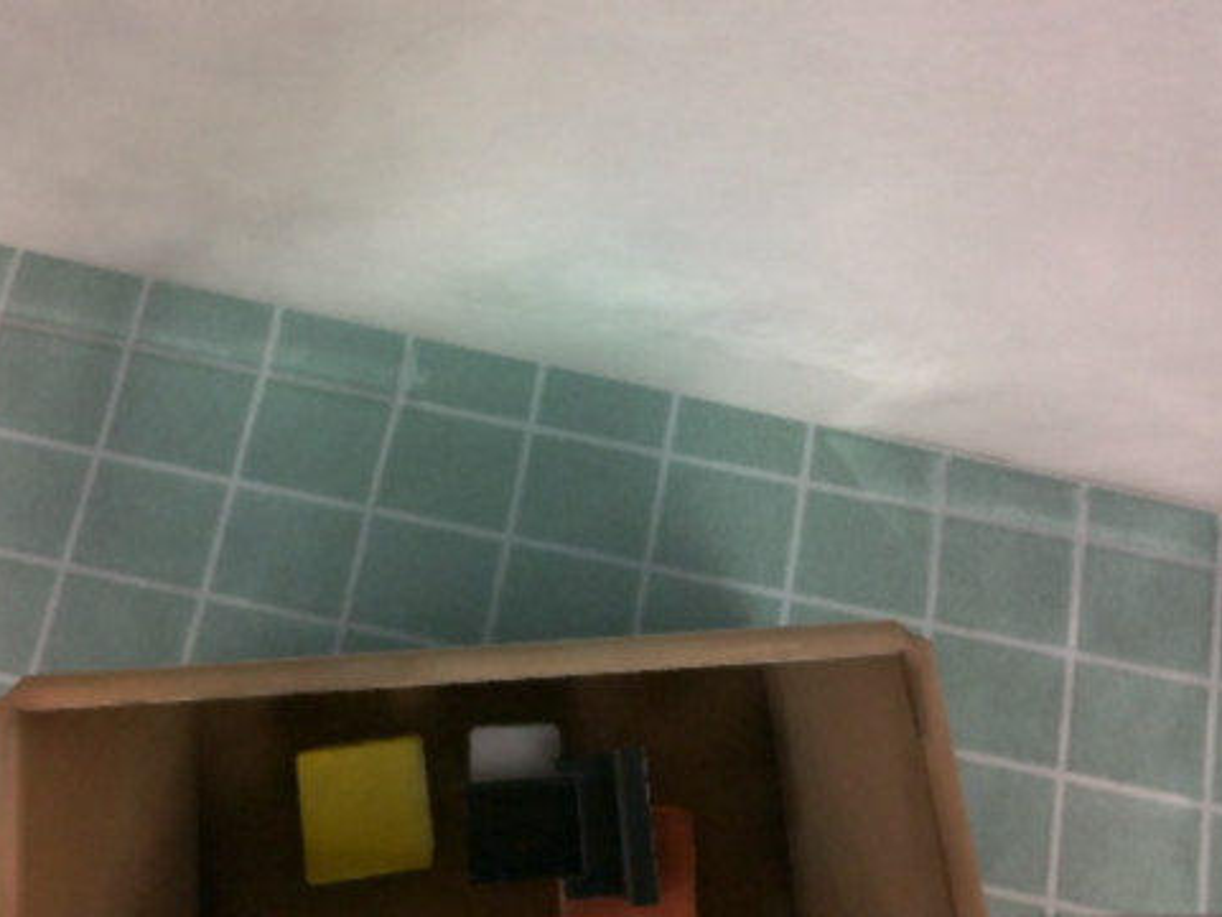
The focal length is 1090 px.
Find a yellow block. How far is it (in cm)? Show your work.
Position in the image: (378, 829)
Edge pixels: (355, 741), (372, 875)
Size in the image = √((372 − 355)² + (875 − 741)²) = 135 px
Real size ≈ 3.6 cm
Distance from the camera = focal length × real size / size in the image = 1090 × 3.6 / 135 = 29.1 cm
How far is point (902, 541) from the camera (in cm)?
36.3
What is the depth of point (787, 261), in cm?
26.0
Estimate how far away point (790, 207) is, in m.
0.24
